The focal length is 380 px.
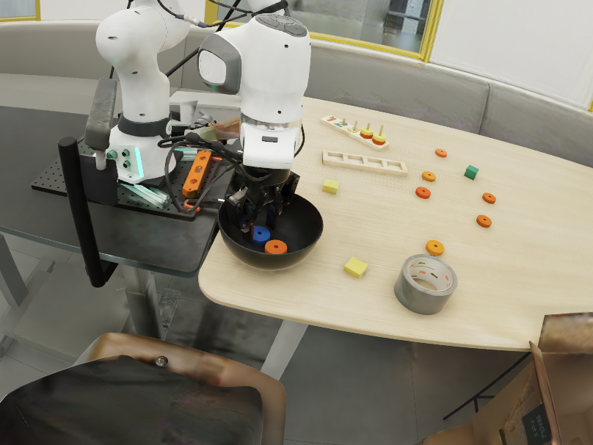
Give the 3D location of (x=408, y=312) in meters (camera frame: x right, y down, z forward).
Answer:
(0.176, 0.144, 0.573)

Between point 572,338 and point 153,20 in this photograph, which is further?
point 153,20

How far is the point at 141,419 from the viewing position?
0.469 meters

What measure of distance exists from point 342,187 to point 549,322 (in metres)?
0.509

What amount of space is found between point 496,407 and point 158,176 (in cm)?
88.2

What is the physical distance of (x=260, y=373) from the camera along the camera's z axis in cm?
73.6

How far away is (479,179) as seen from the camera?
3.158 feet

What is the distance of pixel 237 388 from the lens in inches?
26.70

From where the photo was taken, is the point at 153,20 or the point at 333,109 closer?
the point at 153,20

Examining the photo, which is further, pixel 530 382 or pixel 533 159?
pixel 533 159

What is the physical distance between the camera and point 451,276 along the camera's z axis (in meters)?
0.577

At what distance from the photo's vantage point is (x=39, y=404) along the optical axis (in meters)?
0.402

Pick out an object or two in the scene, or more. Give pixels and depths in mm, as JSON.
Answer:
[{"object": "spirit level", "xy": [202, 159], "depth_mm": 964}, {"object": "wooden tray", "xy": [397, 165], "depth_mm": 938}, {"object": "grey tape roll", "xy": [433, 304], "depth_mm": 553}]

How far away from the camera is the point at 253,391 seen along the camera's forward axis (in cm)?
67.2

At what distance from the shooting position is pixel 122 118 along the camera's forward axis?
765 mm

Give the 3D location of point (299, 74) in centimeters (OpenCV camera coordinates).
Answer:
(0.5, -18.4, 44.8)

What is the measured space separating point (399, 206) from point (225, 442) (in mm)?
576

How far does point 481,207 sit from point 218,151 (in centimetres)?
67.3
